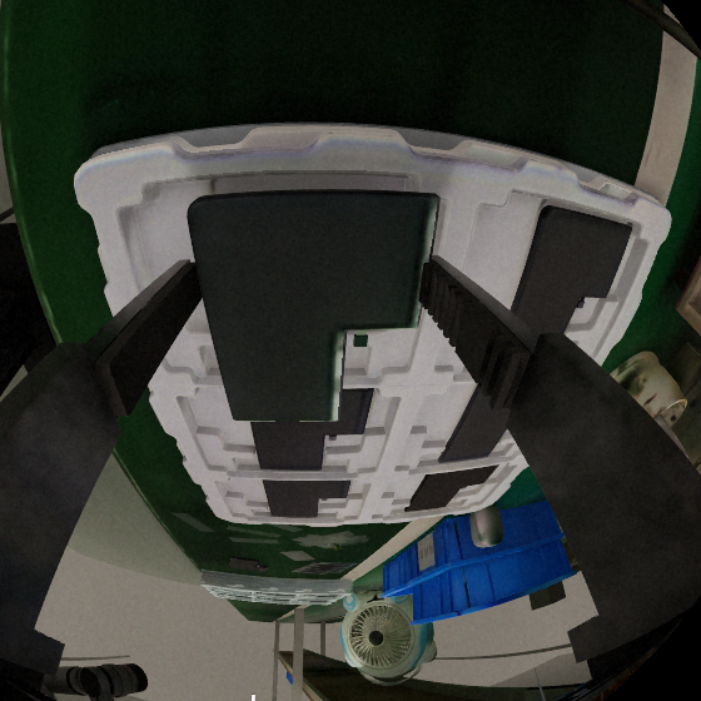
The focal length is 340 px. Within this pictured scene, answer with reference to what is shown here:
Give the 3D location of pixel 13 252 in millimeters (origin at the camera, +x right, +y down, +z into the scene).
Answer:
(-735, -204, 439)

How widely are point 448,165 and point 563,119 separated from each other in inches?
2.56

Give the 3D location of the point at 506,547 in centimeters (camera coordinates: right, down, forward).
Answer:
(20.2, 24.5, 34.2)

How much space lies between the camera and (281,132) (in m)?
0.088

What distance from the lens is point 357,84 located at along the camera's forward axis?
0.086 meters

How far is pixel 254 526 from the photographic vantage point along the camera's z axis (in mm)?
332

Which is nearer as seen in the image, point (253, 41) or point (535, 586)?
point (253, 41)

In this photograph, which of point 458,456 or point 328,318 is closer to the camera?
point 328,318

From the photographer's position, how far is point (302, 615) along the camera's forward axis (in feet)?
3.968

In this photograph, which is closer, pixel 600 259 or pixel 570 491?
pixel 570 491

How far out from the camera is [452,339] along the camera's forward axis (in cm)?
7.5

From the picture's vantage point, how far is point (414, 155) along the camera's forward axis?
0.093 metres

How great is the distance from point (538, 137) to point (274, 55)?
4.08 inches

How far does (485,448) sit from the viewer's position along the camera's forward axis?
234 mm

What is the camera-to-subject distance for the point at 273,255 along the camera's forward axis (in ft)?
0.277

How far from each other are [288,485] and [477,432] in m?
0.143

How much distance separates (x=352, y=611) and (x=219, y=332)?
919 mm

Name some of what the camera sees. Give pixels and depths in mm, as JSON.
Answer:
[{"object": "blue bin", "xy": [434, 600], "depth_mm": 327}, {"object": "white tray", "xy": [204, 582], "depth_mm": 528}]
